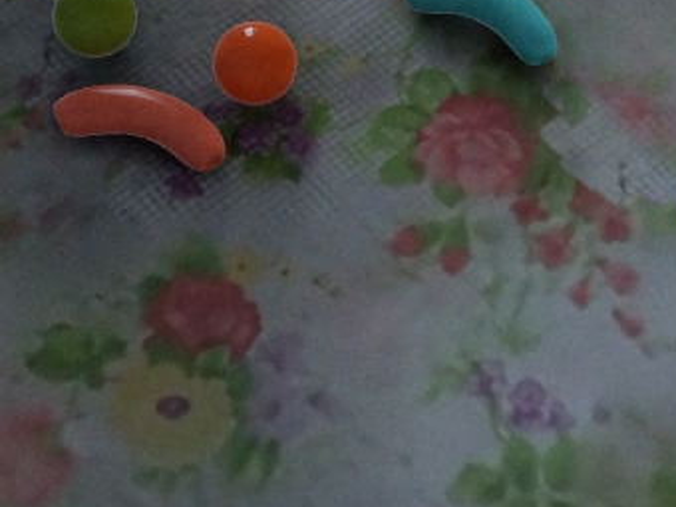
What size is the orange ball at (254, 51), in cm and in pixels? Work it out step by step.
Physical size ≈ 3.2 cm
Edges: (254, 21), (254, 104)
Size in pixels = 104 - 21 = 83 px
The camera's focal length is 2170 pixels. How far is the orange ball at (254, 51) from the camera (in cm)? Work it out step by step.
Distance = focal length · physical size / size in pixels = 2170 · 3.2 / 83 = 83.7 cm
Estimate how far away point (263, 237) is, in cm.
82.8
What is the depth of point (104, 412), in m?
0.781
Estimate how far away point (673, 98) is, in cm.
87.3
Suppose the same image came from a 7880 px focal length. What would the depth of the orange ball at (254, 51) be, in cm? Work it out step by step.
Distance = focal length · physical size / size in pixels = 7880 · 3.2 / 83 = 303.8 cm
